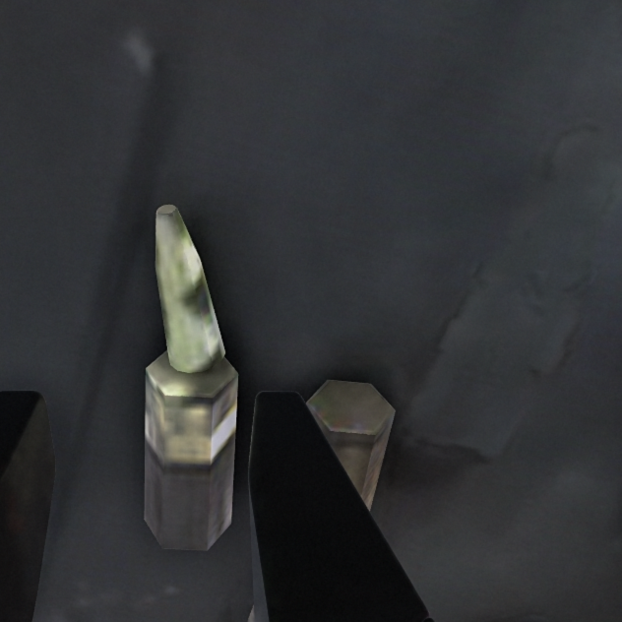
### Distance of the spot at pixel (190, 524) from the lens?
12.6 cm

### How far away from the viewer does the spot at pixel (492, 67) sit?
10.5 cm

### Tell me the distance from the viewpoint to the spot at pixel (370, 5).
10.1 cm

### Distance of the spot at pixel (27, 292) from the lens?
11.9 cm

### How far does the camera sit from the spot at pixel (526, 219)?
11.4 cm

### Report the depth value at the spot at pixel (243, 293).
11.9 cm

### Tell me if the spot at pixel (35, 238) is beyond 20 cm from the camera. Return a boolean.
false

